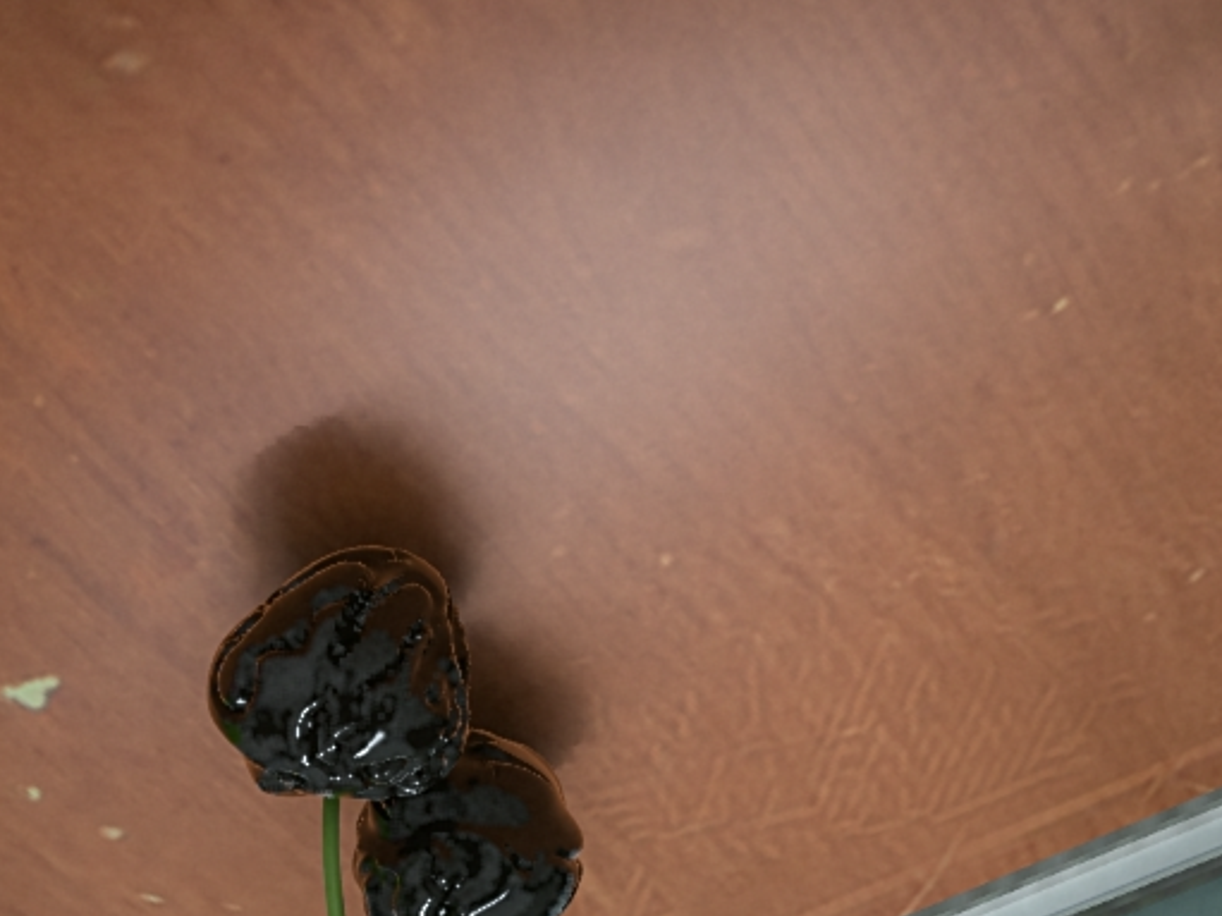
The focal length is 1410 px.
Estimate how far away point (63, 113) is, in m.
0.148
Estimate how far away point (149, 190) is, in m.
0.152
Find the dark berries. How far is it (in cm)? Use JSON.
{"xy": [393, 682], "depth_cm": 15.2}
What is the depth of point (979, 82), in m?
0.149
